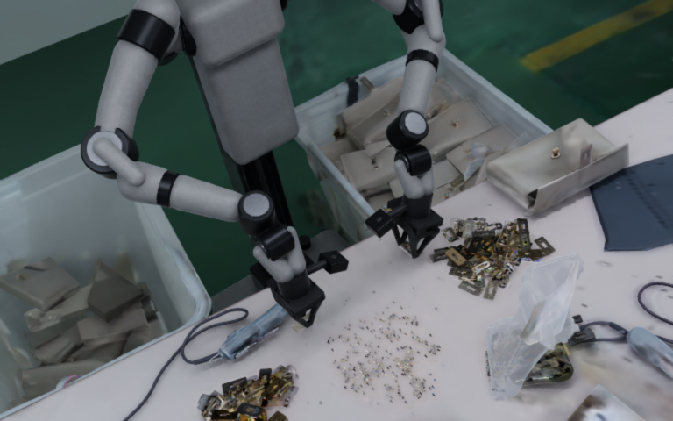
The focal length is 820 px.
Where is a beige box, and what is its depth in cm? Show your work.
Position in the image: (560, 156)
Edge pixels: (504, 192), (608, 140)
Span in pixels = sqrt((608 - 504)^2 + (192 - 140)^2) = 116 px
Actual span: about 24.9 cm
Depth = focal length * actual span / span in pixels = 820 * 24.9 / 116 = 176.0 cm
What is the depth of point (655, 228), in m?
1.622
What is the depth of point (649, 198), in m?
1.682
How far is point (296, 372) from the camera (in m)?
1.517
